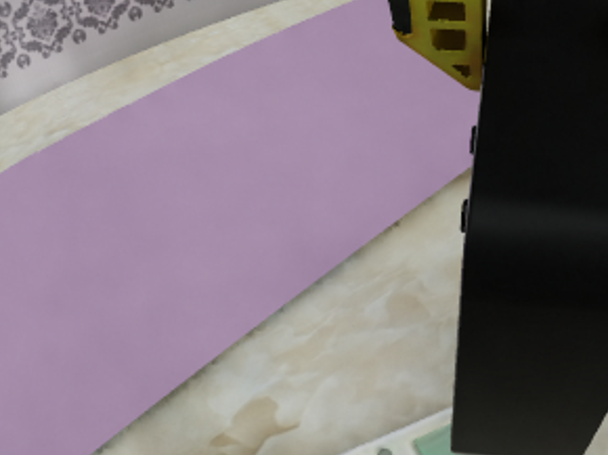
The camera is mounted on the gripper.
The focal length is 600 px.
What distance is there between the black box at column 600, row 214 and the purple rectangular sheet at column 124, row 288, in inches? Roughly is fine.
12
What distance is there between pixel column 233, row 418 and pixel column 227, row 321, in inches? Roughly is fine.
2
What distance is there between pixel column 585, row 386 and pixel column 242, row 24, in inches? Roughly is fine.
22
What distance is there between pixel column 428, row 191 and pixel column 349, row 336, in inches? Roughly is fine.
5
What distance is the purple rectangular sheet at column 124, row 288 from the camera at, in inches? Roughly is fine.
14
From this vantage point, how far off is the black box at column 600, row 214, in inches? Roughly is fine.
4
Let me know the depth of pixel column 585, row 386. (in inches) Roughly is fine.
5
